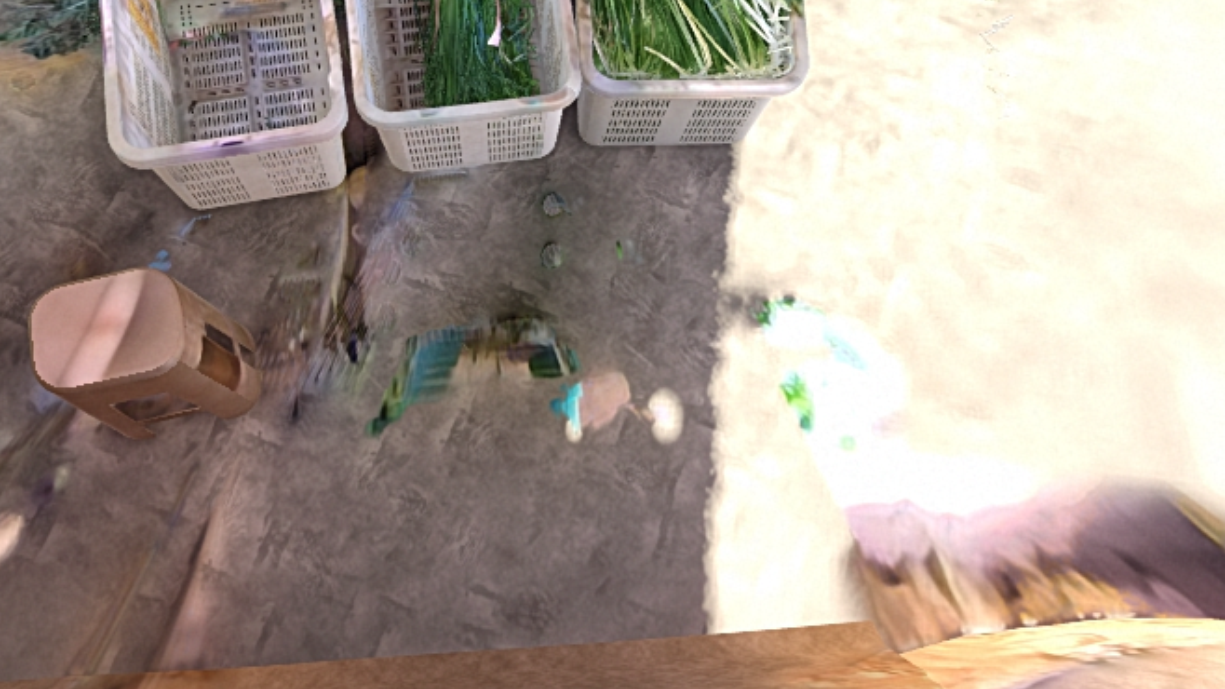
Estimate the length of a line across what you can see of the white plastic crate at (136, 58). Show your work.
Actual size ≈ 48.2 cm
Opposite edges: (102, 50), (335, 21)
Size in pixels = √((335 - 102)² + (50 - 21)²) = 235 px
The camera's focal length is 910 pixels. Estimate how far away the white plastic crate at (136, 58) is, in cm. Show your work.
Depth = focal length · actual size / size in pixels = 910 · 48.2 / 235 = 186.6 cm
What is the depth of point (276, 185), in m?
2.106
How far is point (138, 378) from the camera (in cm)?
161.0
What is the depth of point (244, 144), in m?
1.821
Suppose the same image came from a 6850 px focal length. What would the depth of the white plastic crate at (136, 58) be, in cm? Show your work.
Depth = focal length · actual size / size in pixels = 6850 · 48.2 / 235 = 1405.0 cm
